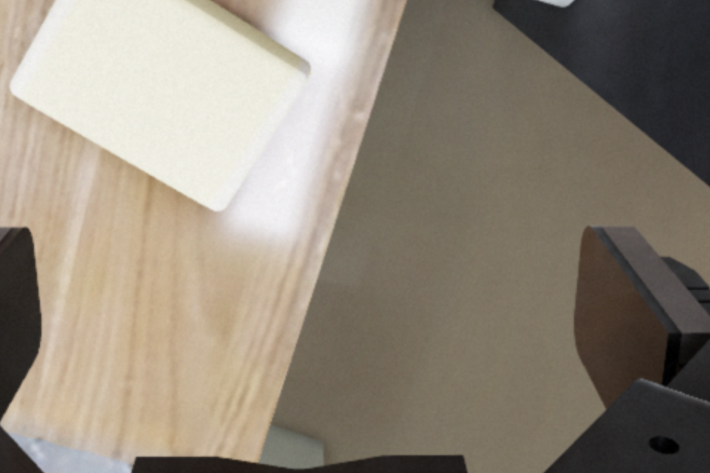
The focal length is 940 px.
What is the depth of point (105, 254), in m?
0.425
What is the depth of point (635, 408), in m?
0.084
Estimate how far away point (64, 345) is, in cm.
43.9
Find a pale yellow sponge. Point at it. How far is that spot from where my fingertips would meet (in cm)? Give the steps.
Where the fingertips would meet: at (309, 266), depth ≈ 15.3 cm
Pale yellow sponge: at (194, 120), depth ≈ 38.8 cm
Ahead = object depth - fingertip depth = 38.8 - 15.3 = 23.5 cm
Right of the fingertips ≈ -5.4 cm
Down from the fingertips ≈ -3.5 cm
Distance = √(ahead² + right² + down²) = √(23.5² + (-5.4)² + (-3.5)²) = 24.4 cm
